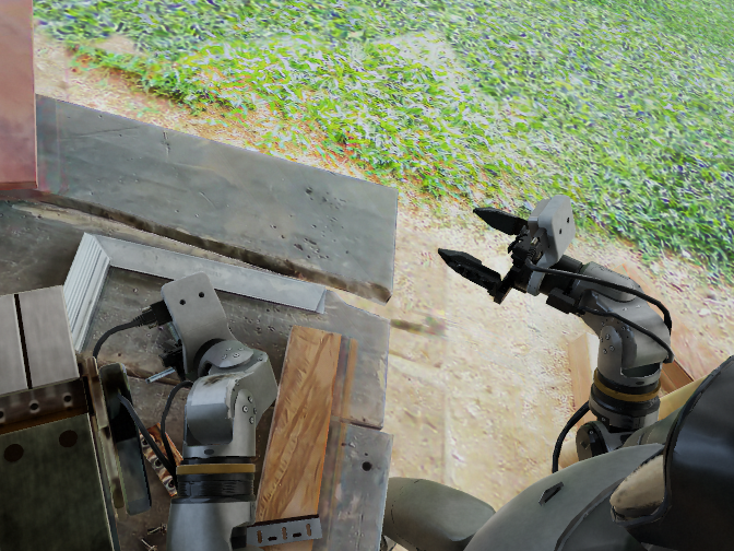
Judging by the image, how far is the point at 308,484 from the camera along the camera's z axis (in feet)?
2.147

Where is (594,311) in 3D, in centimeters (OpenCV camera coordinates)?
(23.0, 3.6, 66.1)

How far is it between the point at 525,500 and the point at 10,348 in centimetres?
44.0

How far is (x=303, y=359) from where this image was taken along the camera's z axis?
0.725 m

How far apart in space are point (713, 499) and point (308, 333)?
0.506 metres

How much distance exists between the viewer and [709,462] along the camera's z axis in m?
0.292

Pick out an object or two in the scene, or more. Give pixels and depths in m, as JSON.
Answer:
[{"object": "l-shaped metal bracket", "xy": [158, 262], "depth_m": 0.755}, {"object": "brown wooden batten", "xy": [308, 371], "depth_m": 0.720}, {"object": "planer blade", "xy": [268, 536], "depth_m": 0.613}, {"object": "electric planer", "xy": [27, 378], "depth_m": 0.495}]

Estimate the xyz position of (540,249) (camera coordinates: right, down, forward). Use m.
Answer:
(0.172, -0.026, 0.646)

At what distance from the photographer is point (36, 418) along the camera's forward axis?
494 millimetres

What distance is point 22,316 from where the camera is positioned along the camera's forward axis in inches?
20.43

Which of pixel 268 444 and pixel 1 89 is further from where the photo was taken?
pixel 1 89

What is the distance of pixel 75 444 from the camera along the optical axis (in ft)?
1.579

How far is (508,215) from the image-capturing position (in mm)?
753

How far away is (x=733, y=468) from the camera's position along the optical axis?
286 millimetres

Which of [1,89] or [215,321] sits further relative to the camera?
[1,89]

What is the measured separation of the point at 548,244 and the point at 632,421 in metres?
0.201

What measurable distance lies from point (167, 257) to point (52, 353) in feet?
0.875

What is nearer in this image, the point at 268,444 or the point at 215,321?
the point at 215,321
